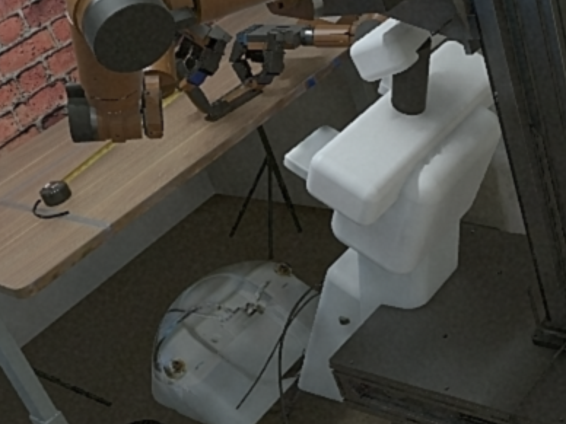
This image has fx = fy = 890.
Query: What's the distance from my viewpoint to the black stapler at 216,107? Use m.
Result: 2.06 metres
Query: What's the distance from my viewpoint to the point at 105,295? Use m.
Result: 3.41 metres
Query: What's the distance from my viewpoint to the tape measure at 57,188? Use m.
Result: 1.93 metres
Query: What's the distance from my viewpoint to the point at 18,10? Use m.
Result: 2.37 metres
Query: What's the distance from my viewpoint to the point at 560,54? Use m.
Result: 1.41 metres
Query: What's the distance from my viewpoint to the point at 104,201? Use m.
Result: 1.87 metres
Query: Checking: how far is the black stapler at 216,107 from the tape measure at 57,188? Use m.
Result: 0.41 metres
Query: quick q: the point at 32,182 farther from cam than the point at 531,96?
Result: Yes
